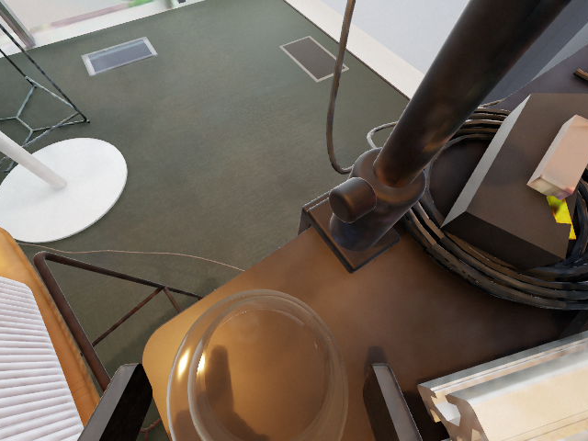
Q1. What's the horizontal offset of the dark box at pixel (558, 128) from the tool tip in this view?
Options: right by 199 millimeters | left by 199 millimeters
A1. right by 199 millimeters

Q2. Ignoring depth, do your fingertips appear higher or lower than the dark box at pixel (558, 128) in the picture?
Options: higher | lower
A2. lower

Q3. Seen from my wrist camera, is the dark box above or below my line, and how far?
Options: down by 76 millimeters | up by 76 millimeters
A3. up by 76 millimeters

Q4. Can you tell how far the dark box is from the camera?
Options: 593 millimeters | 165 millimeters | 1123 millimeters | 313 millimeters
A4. 165 millimeters

